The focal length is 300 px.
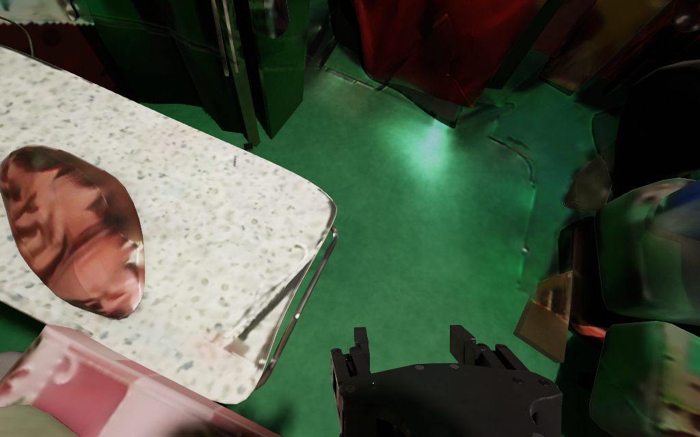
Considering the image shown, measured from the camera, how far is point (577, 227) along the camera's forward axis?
129.2cm

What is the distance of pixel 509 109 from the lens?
5.452 ft

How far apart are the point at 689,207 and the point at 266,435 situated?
108.9cm

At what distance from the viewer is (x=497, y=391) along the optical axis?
0.382 ft

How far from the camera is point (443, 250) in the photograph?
121.1 centimetres

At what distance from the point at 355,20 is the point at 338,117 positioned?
0.552 m

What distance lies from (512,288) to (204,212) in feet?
3.848

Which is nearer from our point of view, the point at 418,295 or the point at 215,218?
the point at 215,218

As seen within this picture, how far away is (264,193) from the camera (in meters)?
0.438

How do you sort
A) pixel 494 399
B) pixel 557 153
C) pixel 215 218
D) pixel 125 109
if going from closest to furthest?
pixel 494 399 < pixel 215 218 < pixel 125 109 < pixel 557 153

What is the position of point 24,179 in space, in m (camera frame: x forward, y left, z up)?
(0.358, 0.391, 0.047)

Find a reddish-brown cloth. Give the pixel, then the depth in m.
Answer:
(101, 222), 0.363 m

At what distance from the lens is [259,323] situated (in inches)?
14.31

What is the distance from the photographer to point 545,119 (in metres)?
1.667

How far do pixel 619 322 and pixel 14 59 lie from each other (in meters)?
1.730

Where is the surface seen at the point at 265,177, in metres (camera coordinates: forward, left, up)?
(0.450, 0.127, 0.062)

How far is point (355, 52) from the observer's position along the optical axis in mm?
1685

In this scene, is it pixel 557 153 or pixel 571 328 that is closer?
pixel 571 328
